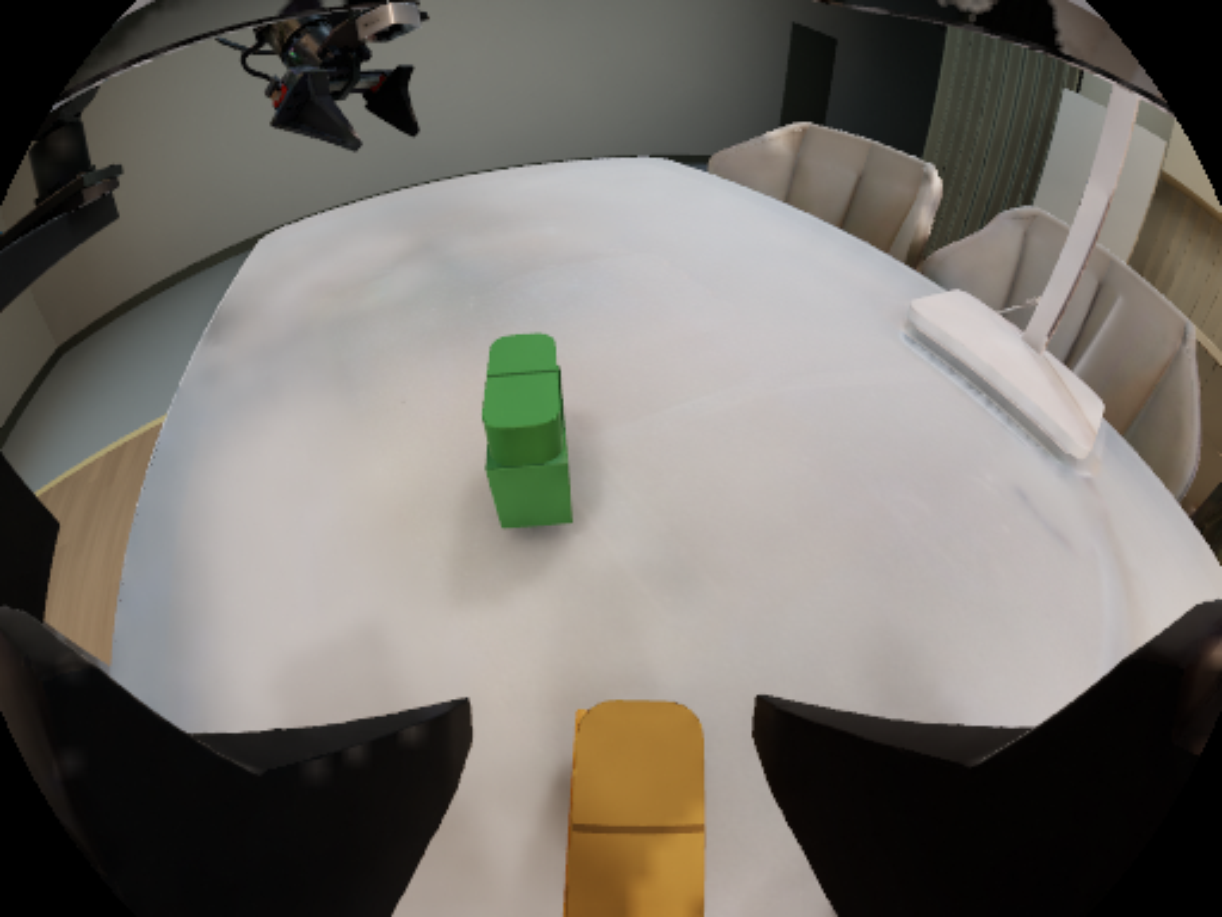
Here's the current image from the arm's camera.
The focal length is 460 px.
Query: distance the white desk lamp at (994,335) and the green block at (533,500)
(Unit: inches)
Result: around 17.2 inches
Query: Could you figure out which of the yellow block at (643,808) and the white desk lamp at (994,335) is farther away?
Result: the white desk lamp
Query: How wide is the green block at (533,500) from the gripper's point of view (inches)?
Result: around 1.1 inches
Query: what depth is the green block at (533,500) at
(Unit: inches)
Result: around 7.0 inches
Query: What's your best estimate of how long the green block at (533,500) is (inches)?
Result: around 3.2 inches
